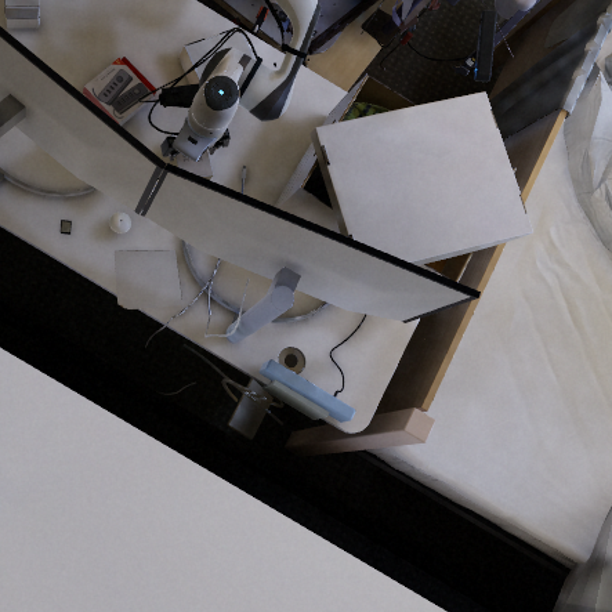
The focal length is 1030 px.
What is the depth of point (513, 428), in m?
2.686
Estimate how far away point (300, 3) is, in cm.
204.3
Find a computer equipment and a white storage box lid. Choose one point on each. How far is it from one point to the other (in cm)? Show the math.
Computer equipment: pixel (11, 80), depth ~ 189.7 cm
White storage box lid: pixel (381, 191), depth ~ 215.5 cm
Gap in the image plane ~ 75.5 cm
Depth gap = 215.5 - 189.7 = 25.8 cm
Distance = sqrt(gap in the image plane**2 + depth gap**2) = sqrt(75.5**2 + 25.8**2) = 79.8 cm
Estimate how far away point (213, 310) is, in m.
2.338
